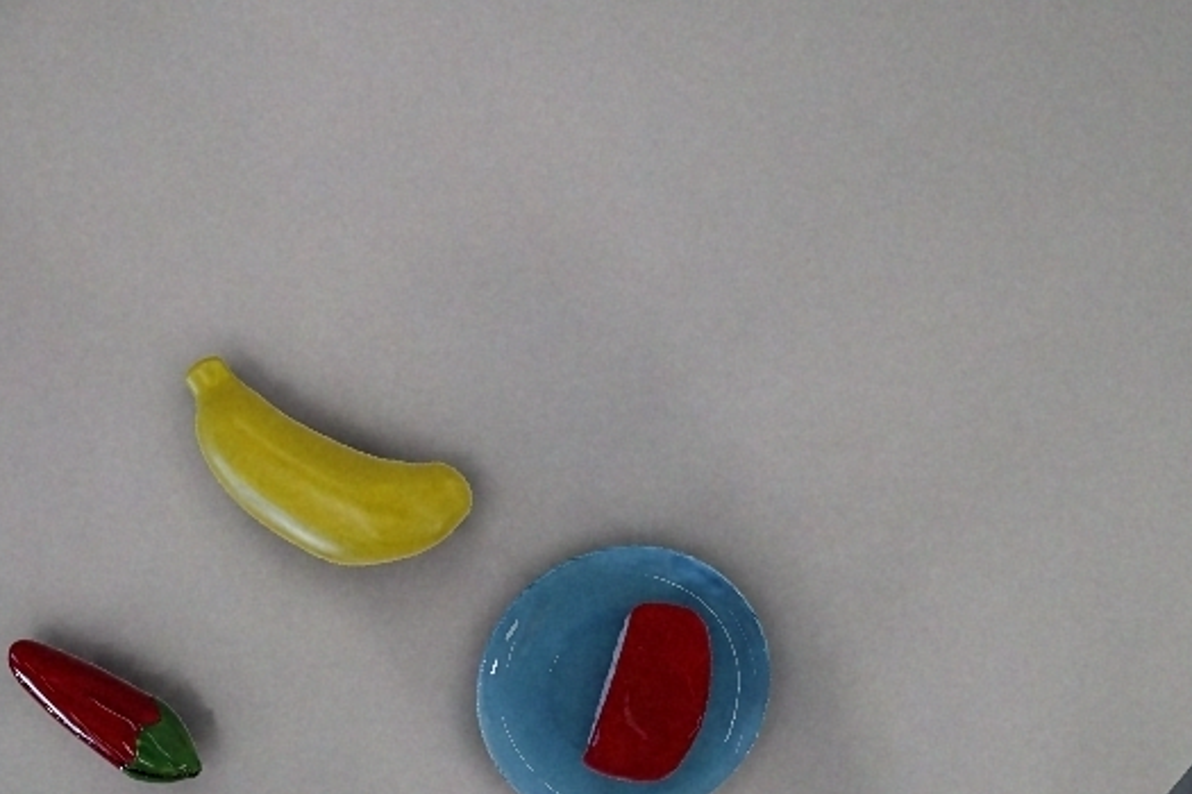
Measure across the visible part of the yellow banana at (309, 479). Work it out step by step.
True size ≈ 3.2 cm
Edges: (282, 537), (330, 437)
Size in pixels = √((330 − 282)² + (537 − 437)²) = 111 px
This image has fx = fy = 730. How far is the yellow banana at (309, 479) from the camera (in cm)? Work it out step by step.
Depth = focal length × true size / size in pixels = 730 × 3.2 / 111 = 21.0 cm
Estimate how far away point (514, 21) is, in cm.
22.6
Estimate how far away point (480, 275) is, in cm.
22.5
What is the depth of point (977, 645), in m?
0.224
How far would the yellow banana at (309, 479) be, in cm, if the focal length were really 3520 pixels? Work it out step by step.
Depth = focal length × true size / size in pixels = 3520 × 3.2 / 111 = 101.5 cm
